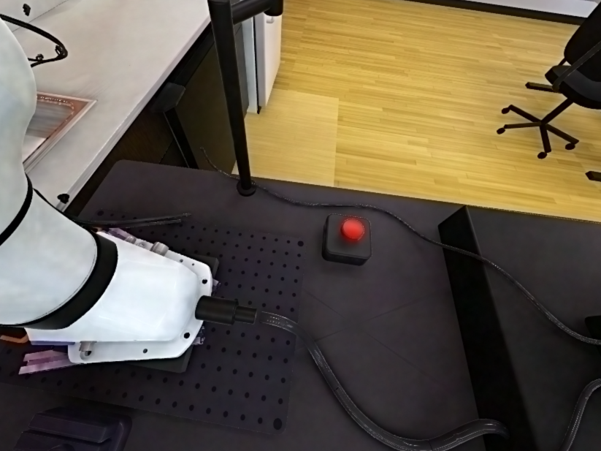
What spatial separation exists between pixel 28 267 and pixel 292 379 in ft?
1.18

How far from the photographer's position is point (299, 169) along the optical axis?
1.68m

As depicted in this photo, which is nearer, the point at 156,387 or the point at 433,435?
the point at 156,387

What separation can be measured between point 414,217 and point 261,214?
0.35 m

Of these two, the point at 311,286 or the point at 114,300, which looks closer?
the point at 114,300

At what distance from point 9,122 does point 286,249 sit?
1.267 ft

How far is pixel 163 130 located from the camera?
753 mm

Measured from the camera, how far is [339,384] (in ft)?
1.24

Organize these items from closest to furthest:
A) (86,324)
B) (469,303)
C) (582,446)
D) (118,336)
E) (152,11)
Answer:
1. (86,324)
2. (118,336)
3. (582,446)
4. (469,303)
5. (152,11)

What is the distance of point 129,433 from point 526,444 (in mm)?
519

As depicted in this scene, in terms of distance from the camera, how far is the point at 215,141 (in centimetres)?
112.7

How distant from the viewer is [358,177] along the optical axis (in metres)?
1.71

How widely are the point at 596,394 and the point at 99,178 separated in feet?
3.20

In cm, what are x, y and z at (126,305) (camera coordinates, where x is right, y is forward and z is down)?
(-21.4, 27.2, 9.5)

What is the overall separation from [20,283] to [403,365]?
0.49 metres

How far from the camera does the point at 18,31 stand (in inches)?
27.93

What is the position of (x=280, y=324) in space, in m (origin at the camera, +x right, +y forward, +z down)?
(-0.032, 0.337, 0.138)

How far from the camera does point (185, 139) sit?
2.753ft

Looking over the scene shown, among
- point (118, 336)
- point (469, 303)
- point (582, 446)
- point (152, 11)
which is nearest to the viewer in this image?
point (118, 336)

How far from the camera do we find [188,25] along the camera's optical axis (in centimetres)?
84.7

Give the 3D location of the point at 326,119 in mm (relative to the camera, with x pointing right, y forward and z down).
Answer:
(211, 1973, -962)

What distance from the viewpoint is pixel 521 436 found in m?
0.32

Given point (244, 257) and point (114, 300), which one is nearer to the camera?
point (114, 300)
